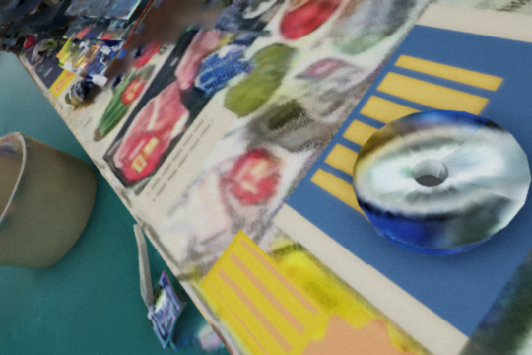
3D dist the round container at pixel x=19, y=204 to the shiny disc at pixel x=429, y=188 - 20.2 cm
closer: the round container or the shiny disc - the shiny disc
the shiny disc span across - 3.9 cm
